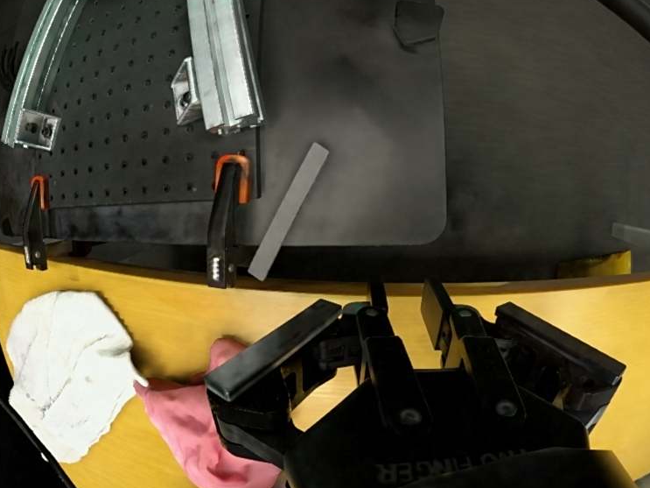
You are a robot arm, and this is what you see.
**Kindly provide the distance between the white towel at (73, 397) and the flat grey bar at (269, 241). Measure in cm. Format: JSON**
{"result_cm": 41.1}

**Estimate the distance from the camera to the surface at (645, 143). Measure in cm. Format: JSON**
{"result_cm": 82.6}

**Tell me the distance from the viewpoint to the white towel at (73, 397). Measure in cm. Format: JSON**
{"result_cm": 35.0}

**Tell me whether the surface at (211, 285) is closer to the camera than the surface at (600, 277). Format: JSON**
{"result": true}

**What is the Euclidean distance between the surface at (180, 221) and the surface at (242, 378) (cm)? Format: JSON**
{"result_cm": 23.8}

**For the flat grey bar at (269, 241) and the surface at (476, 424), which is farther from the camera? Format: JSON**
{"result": "flat grey bar at (269, 241)"}

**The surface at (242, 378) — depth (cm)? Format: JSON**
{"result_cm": 8.2}

